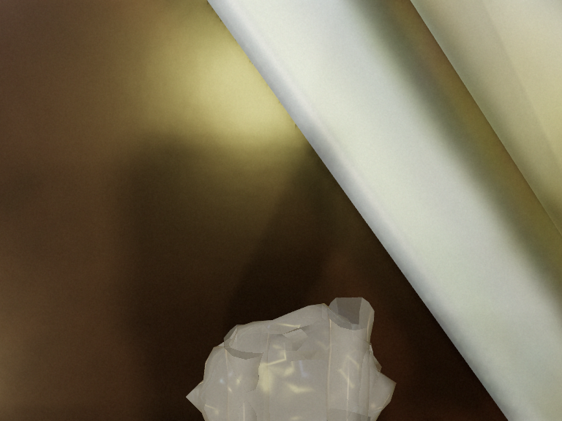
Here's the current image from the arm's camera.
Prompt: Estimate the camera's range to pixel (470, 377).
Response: 12.1 cm.

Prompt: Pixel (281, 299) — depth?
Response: 11.7 cm.

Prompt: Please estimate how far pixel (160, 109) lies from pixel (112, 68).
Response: 0.8 cm.

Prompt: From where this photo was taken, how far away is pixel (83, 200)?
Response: 11.3 cm.

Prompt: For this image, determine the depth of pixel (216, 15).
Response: 10.5 cm.

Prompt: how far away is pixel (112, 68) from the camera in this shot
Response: 10.8 cm.

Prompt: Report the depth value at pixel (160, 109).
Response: 10.9 cm.

